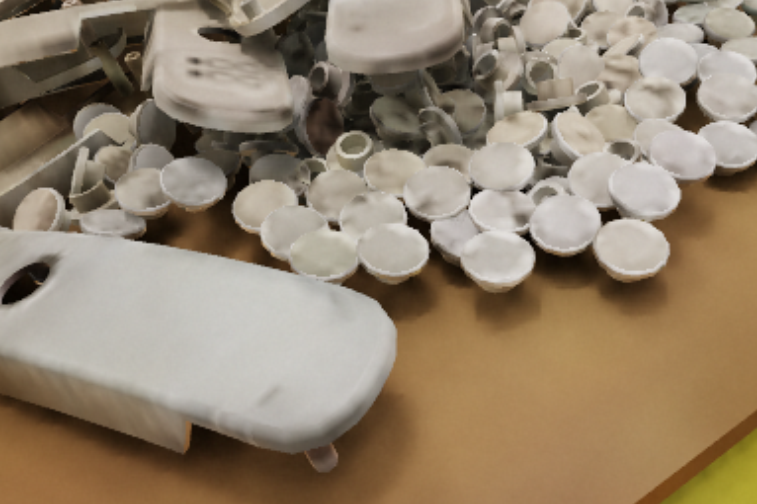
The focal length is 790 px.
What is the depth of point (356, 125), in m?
0.155
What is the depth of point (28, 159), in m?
0.168
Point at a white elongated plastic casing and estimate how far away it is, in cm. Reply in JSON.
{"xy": [99, 350], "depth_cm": 10.4}
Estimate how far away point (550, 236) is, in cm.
12.1
